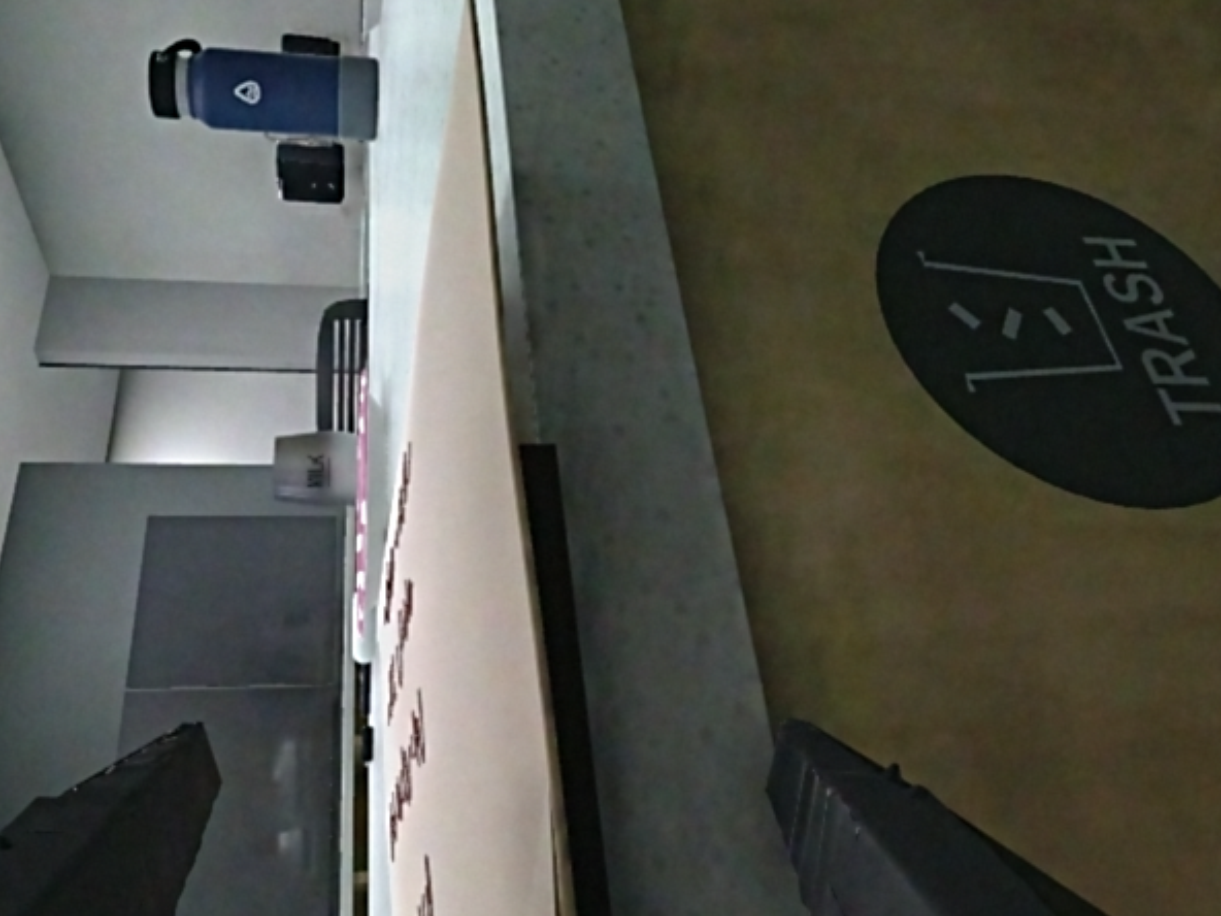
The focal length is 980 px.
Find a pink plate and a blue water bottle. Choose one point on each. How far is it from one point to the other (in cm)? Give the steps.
Pink plate: at (370, 448), depth ≈ 73.9 cm
Blue water bottle: at (273, 108), depth ≈ 106.2 cm
Difference across the image ≈ 39.1 cm
Depth difference = 106.2 - 73.9 = 32.3 cm
Straight-line distance = √(difference across the image² + depth difference²) = √(39.1² + 32.3²) = 50.7 cm
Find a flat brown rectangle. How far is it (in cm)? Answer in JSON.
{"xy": [514, 727], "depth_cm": 12.5}
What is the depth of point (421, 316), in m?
0.22
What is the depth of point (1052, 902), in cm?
8.2
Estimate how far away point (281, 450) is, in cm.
106.8
